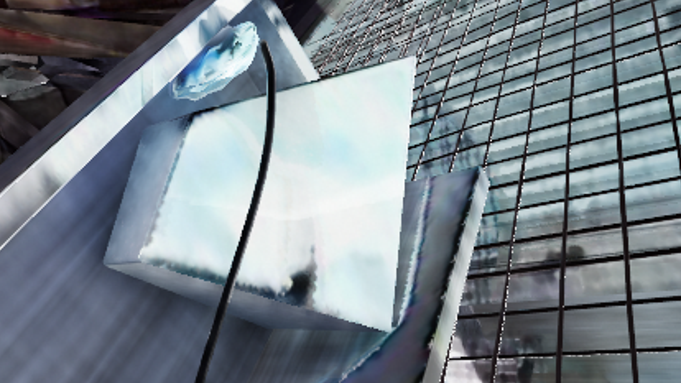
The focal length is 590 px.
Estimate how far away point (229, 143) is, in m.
0.264
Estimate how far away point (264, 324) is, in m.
0.319
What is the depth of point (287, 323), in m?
0.302
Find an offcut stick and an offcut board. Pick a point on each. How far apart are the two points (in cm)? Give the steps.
Offcut stick: at (12, 122), depth ≈ 68.0 cm
Offcut board: at (28, 33), depth ≈ 73.1 cm
Offset across the image ≈ 11.6 cm
Depth offset = 73.1 − 68.0 = 5.1 cm
Distance = √(offset across the image² + depth offset²) = √(11.6² + 5.1²) = 12.7 cm
